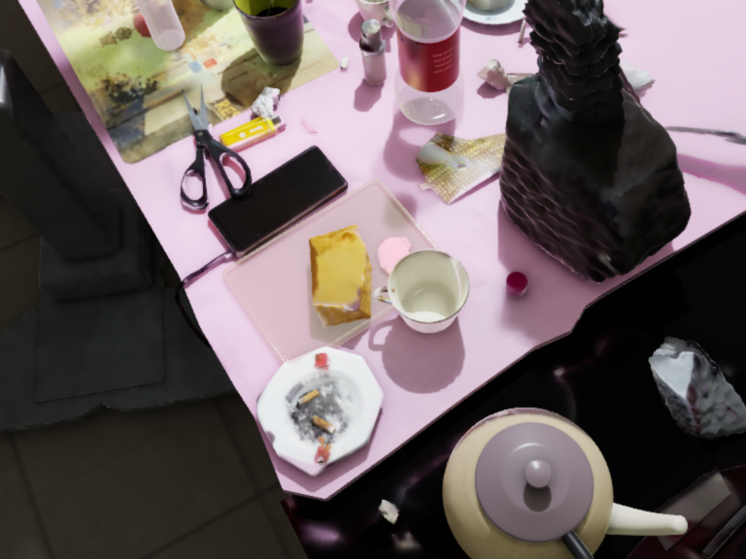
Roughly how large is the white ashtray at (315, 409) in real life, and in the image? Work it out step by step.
Actual size ≈ 13.1 cm
Edges: (268, 438), (373, 375)
Size in pixels = √((373 - 268)² + (438 - 375)²) = 122 px
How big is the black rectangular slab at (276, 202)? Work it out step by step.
Actual size ≈ 16.5 cm
Edges: (222, 236), (334, 166)
Size in pixels = √((334 - 222)² + (236 - 166)²) = 132 px
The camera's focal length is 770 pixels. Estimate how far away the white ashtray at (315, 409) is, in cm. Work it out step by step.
Depth = focal length × actual size / size in pixels = 770 × 13.1 / 122 = 82.7 cm
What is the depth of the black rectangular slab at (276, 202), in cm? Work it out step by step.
Depth = focal length × actual size / size in pixels = 770 × 16.5 / 132 = 96.2 cm
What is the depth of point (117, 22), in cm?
110.4
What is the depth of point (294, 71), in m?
1.067
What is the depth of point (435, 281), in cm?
91.4
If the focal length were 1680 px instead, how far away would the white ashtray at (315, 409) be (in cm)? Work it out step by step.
Depth = focal length × actual size / size in pixels = 1680 × 13.1 / 122 = 180.4 cm
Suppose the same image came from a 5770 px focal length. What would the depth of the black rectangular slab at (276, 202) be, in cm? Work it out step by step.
Depth = focal length × actual size / size in pixels = 5770 × 16.5 / 132 = 721.2 cm
